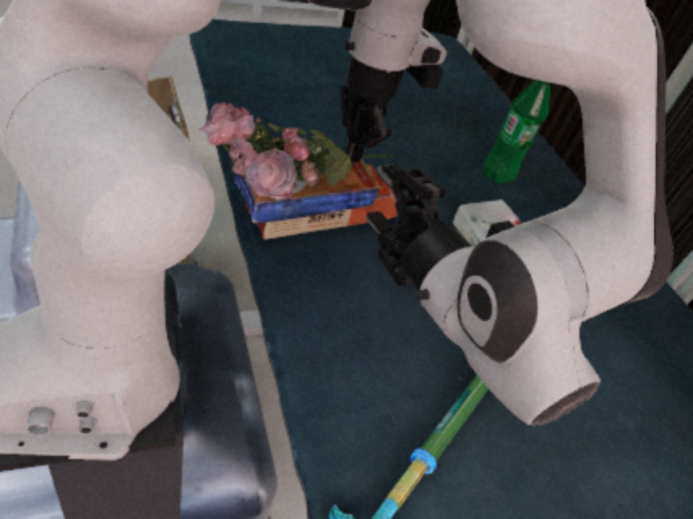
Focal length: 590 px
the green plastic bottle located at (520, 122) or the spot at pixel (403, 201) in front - The spot at pixel (403, 201)
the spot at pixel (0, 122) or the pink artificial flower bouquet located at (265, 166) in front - The spot at pixel (0, 122)
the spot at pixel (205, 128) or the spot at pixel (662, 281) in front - The spot at pixel (662, 281)
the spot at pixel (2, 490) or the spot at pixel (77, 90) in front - The spot at pixel (77, 90)
